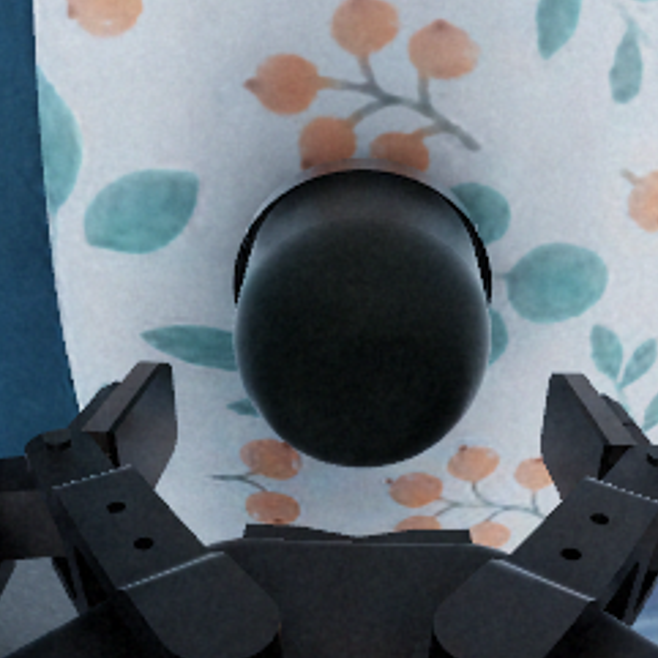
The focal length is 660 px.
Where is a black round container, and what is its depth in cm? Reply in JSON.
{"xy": [413, 339], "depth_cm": 15.5}
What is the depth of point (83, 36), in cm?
18.2
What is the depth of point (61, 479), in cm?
9.1
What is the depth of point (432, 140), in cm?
20.2
